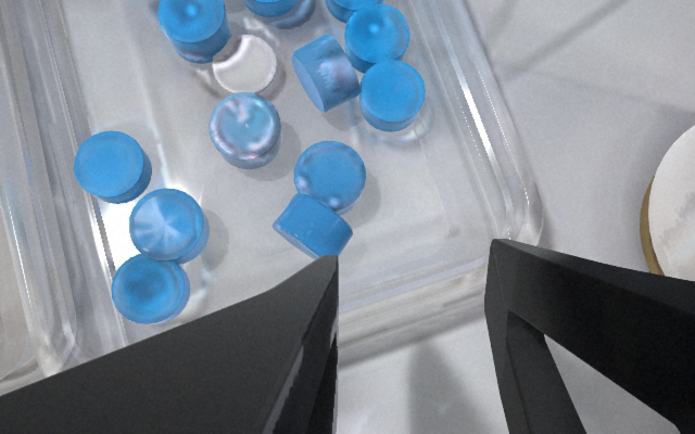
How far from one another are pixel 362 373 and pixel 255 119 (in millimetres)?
76

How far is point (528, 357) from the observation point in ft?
0.31

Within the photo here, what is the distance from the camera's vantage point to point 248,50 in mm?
181

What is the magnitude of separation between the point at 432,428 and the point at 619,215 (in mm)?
82

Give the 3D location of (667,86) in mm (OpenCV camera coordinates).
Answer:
(99, -40, 191)

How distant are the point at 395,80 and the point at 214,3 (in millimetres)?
55

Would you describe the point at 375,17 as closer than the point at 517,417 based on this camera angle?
No

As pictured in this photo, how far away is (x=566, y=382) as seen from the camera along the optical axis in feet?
0.56

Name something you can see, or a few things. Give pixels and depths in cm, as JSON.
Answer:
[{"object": "white disc", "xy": [237, 58], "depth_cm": 18.0}, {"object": "short blue cylinder", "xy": [147, 300], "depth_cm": 16.1}]

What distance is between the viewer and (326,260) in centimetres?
9.8

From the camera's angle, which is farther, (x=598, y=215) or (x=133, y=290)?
(x=598, y=215)

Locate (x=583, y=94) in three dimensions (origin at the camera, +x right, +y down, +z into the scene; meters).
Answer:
(0.072, -0.037, 0.189)

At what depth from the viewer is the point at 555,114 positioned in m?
0.19

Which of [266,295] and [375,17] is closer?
[266,295]

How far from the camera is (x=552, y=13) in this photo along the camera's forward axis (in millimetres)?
195

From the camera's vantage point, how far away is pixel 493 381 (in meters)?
0.17

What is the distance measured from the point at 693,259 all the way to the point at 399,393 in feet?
0.27

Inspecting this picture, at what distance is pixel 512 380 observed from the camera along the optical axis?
93 millimetres
